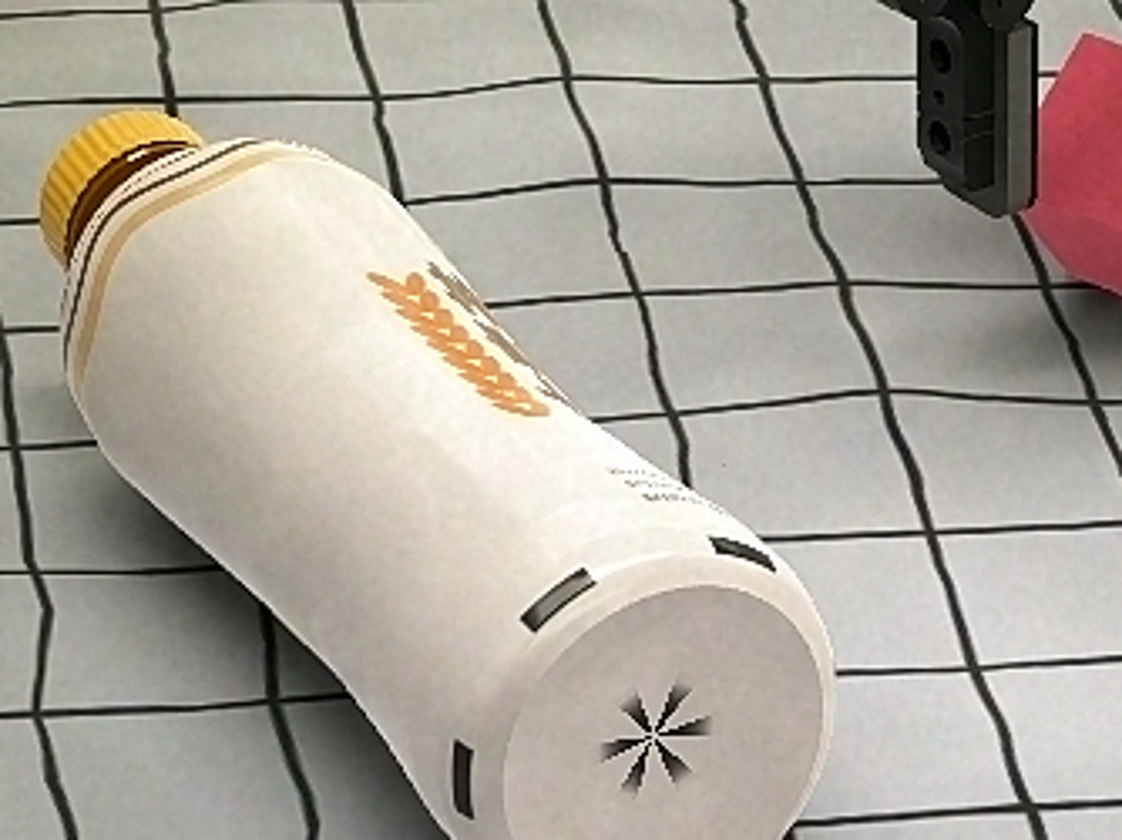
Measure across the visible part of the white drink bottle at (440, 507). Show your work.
True span ≈ 5.7 cm
Opposite edges: (306, 642), (559, 389)
Apparent span = √((559 − 306)² + (642 − 389)²) = 358 px
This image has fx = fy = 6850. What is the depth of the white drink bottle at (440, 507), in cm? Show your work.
Distance = focal length × true span ÷ apparent span = 6850 × 5.7 ÷ 358 = 109.1 cm
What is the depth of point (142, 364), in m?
1.125
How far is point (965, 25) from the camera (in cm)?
120.4
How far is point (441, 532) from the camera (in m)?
1.050
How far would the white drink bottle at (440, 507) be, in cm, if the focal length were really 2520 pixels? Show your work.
Distance = focal length × true span ÷ apparent span = 2520 × 5.7 ÷ 358 = 40.1 cm
